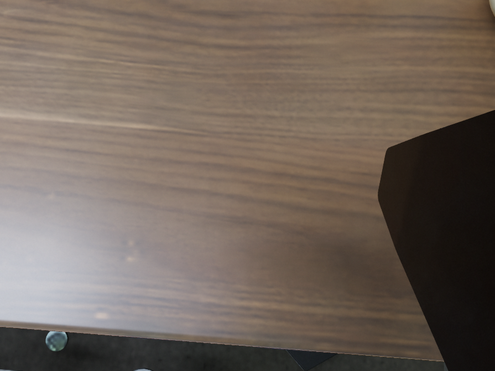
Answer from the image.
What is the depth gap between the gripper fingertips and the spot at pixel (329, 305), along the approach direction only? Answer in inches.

4.8 inches

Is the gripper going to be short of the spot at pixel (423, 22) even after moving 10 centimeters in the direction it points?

yep

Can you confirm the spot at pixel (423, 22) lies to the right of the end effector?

yep

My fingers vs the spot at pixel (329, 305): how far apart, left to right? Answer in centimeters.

right: 6.7 centimeters

